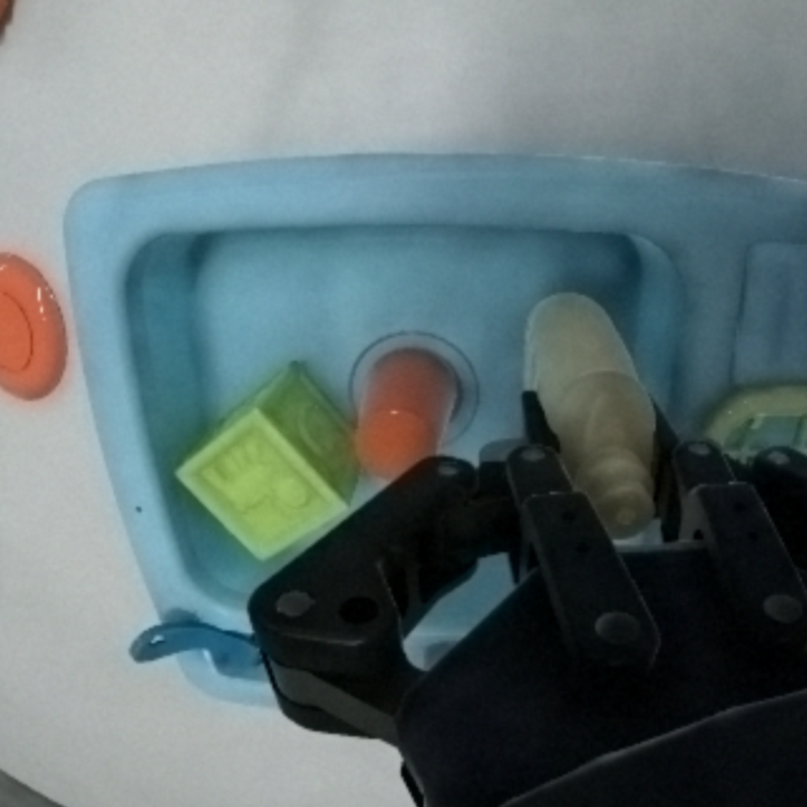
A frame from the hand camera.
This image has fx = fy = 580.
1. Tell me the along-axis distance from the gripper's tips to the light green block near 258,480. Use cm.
Roughly 3 cm ahead of the tips.
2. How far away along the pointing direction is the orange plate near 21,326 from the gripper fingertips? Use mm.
Approx. 113 mm.
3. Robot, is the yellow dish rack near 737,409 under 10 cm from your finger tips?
Yep
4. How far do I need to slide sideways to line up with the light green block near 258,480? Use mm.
117 mm left or so.
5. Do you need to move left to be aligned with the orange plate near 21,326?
Yep
